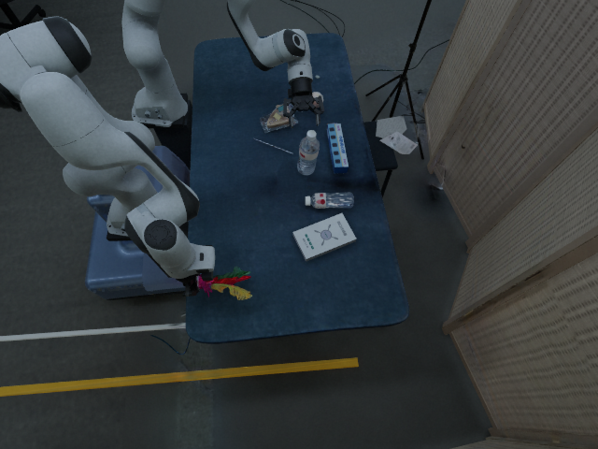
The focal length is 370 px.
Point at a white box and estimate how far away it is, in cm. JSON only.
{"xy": [328, 238], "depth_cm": 126.7}
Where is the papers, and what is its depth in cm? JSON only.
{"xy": [395, 142], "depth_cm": 183.6}
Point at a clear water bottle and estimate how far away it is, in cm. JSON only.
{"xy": [312, 149], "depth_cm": 127.0}
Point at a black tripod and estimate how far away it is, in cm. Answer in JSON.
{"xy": [401, 81], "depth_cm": 219.4}
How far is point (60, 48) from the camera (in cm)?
68.5
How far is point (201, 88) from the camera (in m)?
1.611
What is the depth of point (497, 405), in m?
1.574
